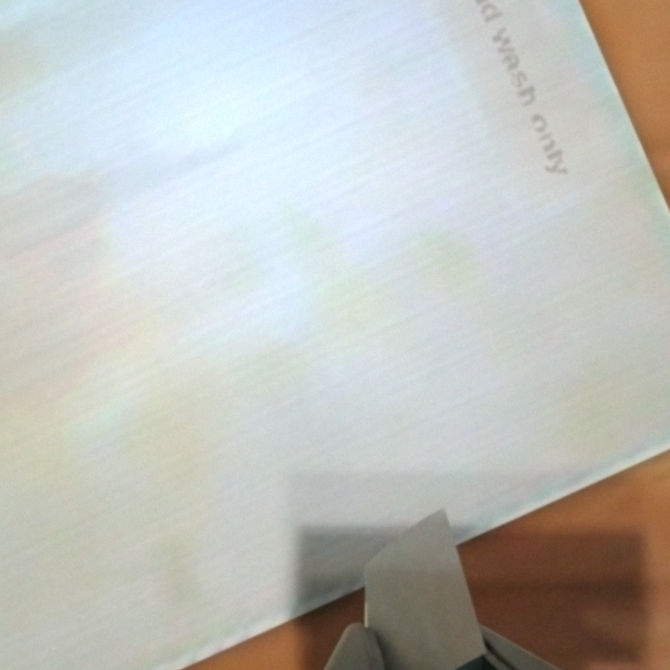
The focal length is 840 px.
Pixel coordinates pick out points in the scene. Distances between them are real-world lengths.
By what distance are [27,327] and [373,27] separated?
0.131m

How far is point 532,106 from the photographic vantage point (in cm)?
24.4

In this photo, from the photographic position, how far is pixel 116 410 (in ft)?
0.793

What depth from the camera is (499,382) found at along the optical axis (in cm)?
24.5

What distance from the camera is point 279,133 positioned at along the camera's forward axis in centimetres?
24.2

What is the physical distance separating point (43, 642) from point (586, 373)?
0.177 meters

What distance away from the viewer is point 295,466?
0.243 m

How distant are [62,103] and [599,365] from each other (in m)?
0.171

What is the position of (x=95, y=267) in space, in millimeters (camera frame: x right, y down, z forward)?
(-69, -19, 241)

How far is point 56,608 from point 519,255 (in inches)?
6.67

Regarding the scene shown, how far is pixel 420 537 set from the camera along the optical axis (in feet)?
0.356

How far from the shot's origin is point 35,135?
240mm

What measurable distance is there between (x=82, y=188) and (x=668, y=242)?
0.554ft

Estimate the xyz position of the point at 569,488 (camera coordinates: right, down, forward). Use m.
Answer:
(0.068, 0.045, 0.245)

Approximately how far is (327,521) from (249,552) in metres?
0.024

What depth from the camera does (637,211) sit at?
245 millimetres

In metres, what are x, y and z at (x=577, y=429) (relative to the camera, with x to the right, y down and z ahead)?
(0.070, 0.027, 0.245)

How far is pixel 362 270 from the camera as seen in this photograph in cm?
24.3
